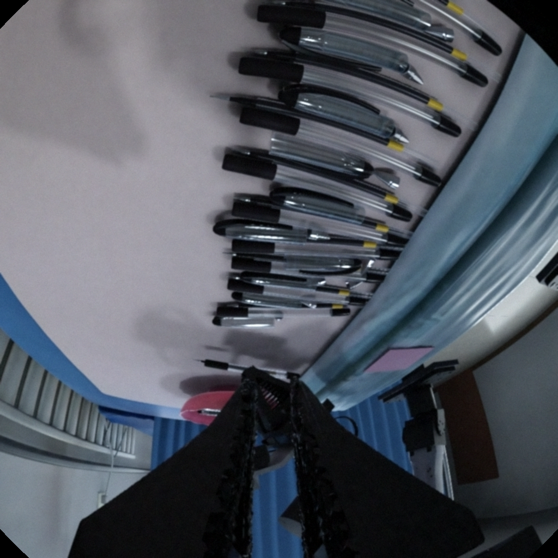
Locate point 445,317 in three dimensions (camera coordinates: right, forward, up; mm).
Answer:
(151, 199, -35)

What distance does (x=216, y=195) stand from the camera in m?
0.147

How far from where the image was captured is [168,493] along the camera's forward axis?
30 millimetres

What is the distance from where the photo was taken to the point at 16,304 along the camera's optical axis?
8.66 inches

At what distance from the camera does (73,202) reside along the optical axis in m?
0.134

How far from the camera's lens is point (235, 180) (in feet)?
0.460

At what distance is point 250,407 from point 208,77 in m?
0.139

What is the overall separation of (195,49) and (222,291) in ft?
0.588

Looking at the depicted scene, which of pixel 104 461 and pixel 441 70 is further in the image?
pixel 104 461

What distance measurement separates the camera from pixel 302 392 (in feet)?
0.252

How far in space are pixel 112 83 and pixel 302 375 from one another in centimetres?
41.4

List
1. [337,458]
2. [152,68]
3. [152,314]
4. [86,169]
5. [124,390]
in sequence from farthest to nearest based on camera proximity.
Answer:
[124,390] → [152,314] → [86,169] → [152,68] → [337,458]

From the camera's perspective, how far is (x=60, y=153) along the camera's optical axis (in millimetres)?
106

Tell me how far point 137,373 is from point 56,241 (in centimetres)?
29.9

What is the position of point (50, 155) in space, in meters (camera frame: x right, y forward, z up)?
(-0.145, 0.105, 0.078)

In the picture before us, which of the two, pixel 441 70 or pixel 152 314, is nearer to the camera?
pixel 441 70

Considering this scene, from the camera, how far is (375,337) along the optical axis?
24.2 cm
